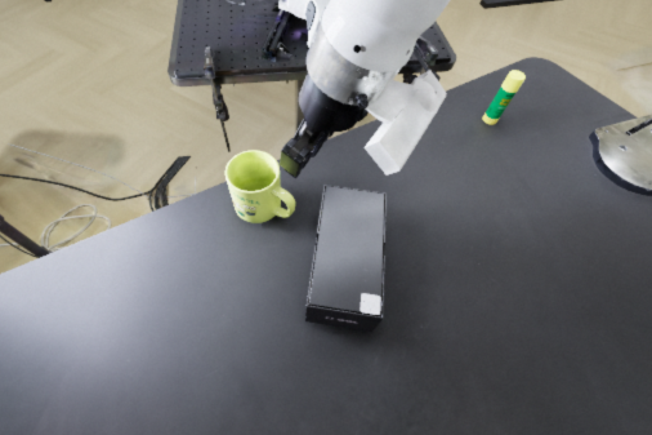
| the yellow-green cup near x=255, y=207 width across | 0.086 m |
| the black box near x=347, y=242 distance to camera | 0.506 m |
| the yellow-green cup near x=255, y=207 major axis length | 0.121 m |
| the yellow-green cup near x=255, y=207 camera distance | 0.561 m |
| the black box near x=347, y=242 width | 0.093 m |
